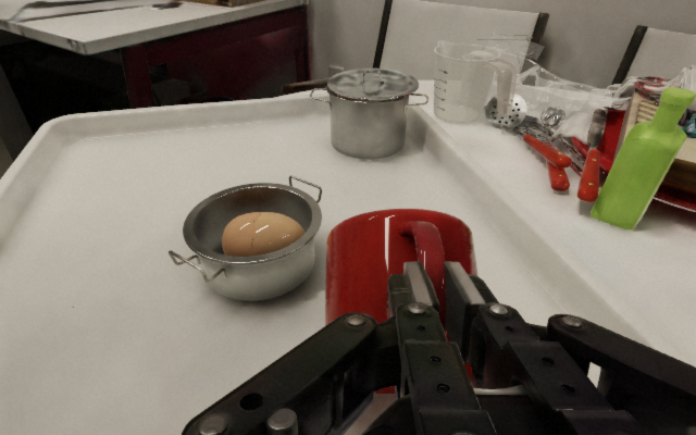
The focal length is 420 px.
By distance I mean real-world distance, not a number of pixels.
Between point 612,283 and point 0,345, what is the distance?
434 millimetres

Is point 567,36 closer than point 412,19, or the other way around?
point 567,36

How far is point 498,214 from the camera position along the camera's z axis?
1.218ft

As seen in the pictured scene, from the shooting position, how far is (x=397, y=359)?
0.118 metres

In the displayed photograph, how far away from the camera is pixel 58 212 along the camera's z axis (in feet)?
1.294

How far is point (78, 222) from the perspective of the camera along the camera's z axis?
382 mm

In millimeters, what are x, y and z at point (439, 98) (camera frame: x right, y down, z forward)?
(122, -158, 562)

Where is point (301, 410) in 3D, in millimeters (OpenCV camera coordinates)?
(-10, 42, 92)

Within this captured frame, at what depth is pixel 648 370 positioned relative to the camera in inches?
3.84

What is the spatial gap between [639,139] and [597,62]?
0.882 metres

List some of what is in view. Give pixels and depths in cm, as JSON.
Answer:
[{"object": "shallow metal pot", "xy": [268, 271], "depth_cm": 28.8}, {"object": "green bottle", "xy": [642, 151], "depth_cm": 34.6}, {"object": "steel pot", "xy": [352, 120], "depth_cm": 45.4}, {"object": "clear measuring cup", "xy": [472, 71], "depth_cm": 52.0}, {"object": "red handled utensil", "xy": [557, 158], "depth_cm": 44.3}]

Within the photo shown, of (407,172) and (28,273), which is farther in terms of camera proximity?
(407,172)

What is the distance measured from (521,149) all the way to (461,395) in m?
0.483

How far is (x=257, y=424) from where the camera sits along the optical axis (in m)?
0.081

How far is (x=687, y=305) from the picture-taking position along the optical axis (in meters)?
0.310

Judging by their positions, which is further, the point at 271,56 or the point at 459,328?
the point at 271,56

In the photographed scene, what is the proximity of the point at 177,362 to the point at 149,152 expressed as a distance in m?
0.308

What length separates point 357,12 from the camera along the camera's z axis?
4.552ft
